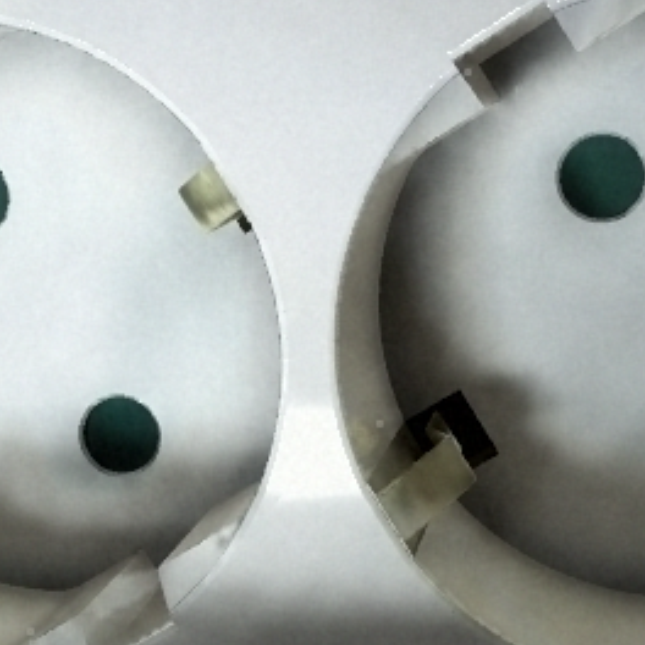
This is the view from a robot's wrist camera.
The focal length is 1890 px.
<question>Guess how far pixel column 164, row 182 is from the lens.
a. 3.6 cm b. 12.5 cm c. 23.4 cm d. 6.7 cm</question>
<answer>b. 12.5 cm</answer>
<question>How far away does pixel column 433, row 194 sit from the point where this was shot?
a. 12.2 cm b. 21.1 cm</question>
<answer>a. 12.2 cm</answer>
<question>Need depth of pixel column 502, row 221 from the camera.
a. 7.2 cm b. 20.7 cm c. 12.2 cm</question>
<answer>c. 12.2 cm</answer>
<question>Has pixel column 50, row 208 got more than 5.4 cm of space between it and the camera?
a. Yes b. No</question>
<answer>a. Yes</answer>
